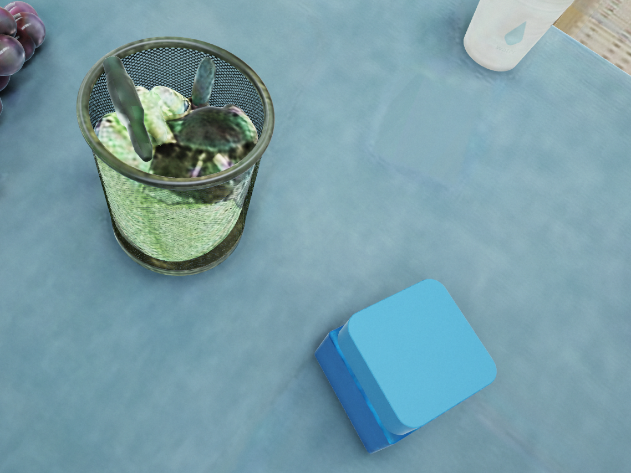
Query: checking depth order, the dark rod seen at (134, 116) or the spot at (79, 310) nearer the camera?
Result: dark rod seen at (134, 116)
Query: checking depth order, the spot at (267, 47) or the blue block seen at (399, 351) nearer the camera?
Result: blue block seen at (399, 351)
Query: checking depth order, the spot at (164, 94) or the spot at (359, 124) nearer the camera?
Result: spot at (164, 94)
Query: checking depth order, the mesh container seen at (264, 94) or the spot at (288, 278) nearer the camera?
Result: mesh container seen at (264, 94)
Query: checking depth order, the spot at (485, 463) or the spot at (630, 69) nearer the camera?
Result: spot at (485, 463)
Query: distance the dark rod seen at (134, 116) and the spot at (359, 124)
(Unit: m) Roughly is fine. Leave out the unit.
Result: 0.20
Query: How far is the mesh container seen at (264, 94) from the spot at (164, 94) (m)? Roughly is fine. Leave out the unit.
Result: 0.05
